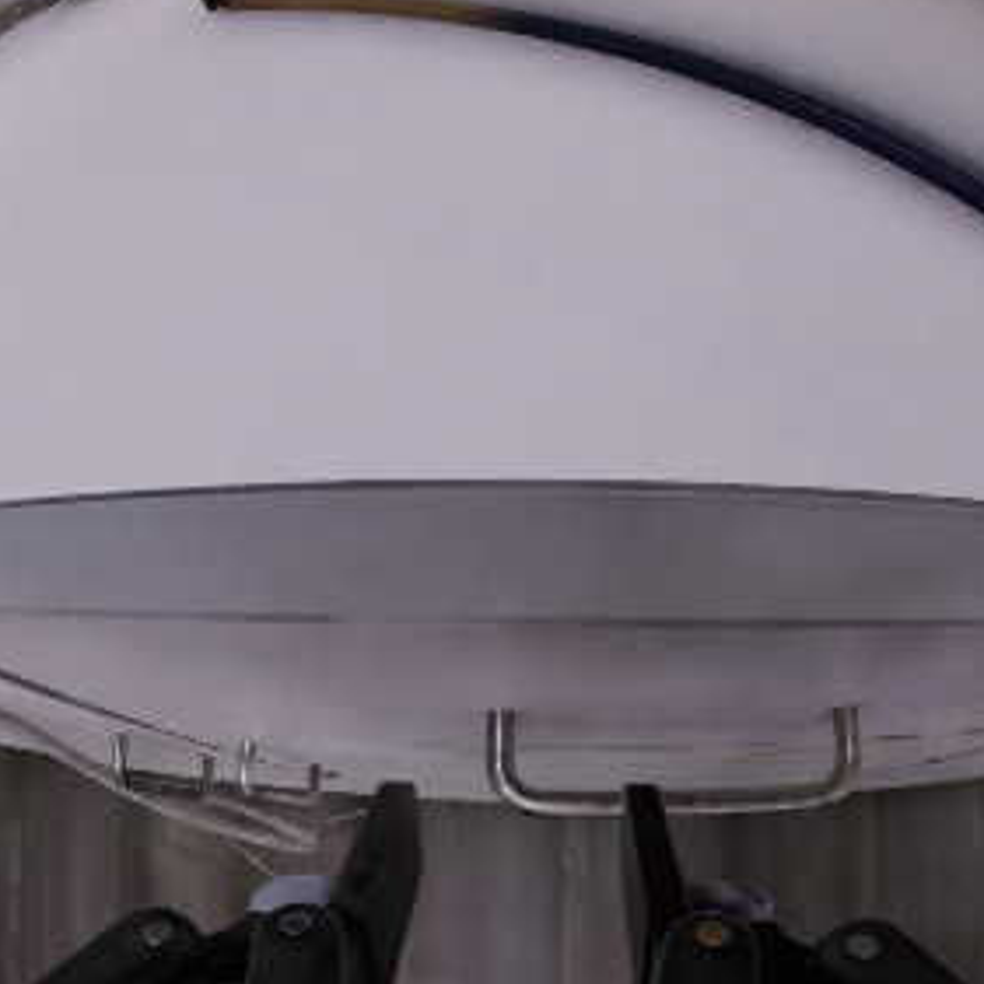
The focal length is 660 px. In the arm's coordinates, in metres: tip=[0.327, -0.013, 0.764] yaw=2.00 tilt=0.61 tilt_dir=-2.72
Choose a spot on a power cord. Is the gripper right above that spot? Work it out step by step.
Power cord: at (82, 761)
Where the gripper would land: (546, 824)
Gap right in the image ≈ -0.255 m
Gap up in the image ≈ 0.014 m
Image right, in the arm's axes = (cos(yaw), sin(yaw)) = (cos(2.00), sin(2.00)) = (-0.416, 0.909)
Image up, in the arm's axes = (-sin(yaw), cos(yaw)) = (-0.909, -0.416)
Move = gap right · image right + gap up · image up = -0.255 · (-0.416, 0.909) + 0.014 · (-0.909, -0.416) = (0.093, -0.238) m
Target = tip + move = (0.327, -0.013) + (0.093, -0.238) = (0.420, -0.251) m
Length of the move = √(0.093² + (-0.238)²) = 0.256 m
Lined up (within 0.02 m)? 0.256 ≥ 0.02, so no
